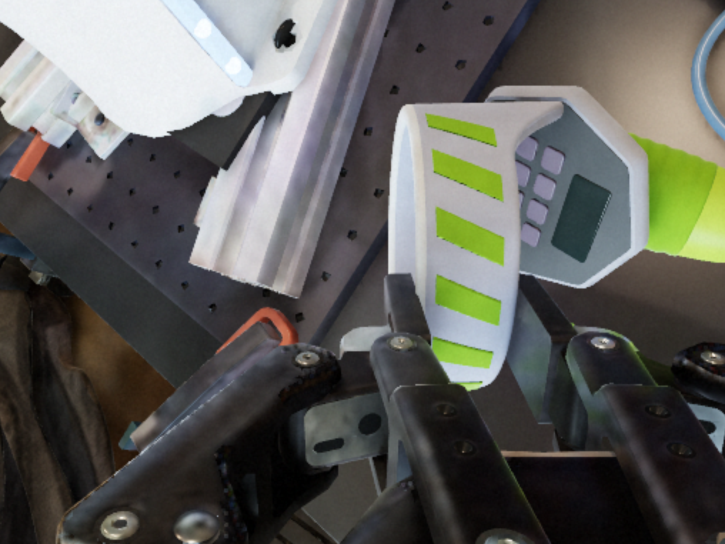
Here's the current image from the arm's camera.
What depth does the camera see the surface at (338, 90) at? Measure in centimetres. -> 34.0 centimetres
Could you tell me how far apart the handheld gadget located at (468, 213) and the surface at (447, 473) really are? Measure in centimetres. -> 8.3 centimetres
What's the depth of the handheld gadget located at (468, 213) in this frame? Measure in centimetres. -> 15.4 centimetres
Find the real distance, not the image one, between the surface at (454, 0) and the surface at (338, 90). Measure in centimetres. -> 7.5 centimetres
